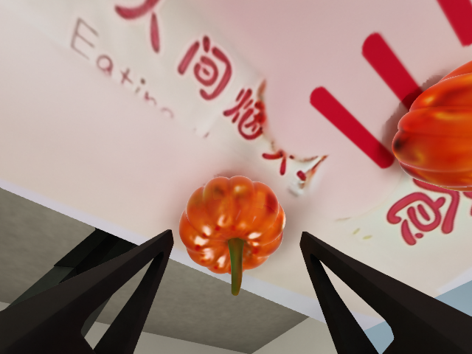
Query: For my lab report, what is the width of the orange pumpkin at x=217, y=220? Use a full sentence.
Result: Side to side, the width of the orange pumpkin at x=217, y=220 is about 74mm.
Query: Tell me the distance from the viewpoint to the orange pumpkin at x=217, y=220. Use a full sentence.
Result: The orange pumpkin at x=217, y=220 is at a depth of 88mm.
